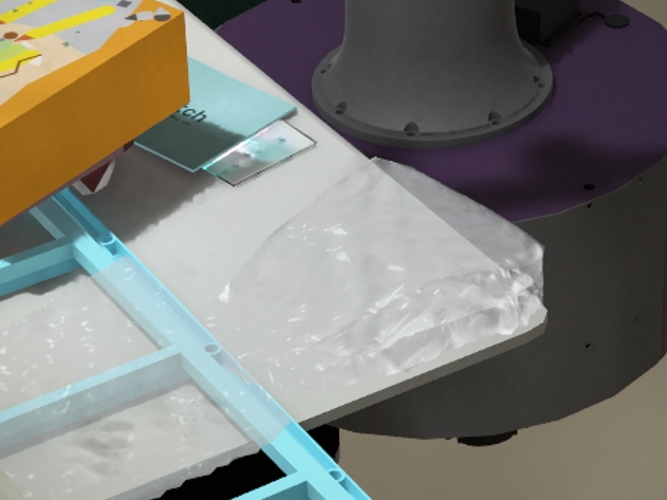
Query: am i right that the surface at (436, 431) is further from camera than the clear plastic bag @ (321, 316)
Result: Yes
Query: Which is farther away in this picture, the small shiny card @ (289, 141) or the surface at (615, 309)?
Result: surface at (615, 309)
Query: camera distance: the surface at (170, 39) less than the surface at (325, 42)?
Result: Yes
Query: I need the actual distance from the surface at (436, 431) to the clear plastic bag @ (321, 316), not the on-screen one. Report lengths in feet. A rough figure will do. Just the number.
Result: 3
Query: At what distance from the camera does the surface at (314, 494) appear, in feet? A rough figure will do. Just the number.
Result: 4
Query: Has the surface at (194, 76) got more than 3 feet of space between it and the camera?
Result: Yes
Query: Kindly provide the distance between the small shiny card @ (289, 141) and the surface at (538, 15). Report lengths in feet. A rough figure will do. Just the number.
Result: 3
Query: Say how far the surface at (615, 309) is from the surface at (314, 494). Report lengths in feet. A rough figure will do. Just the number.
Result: 4
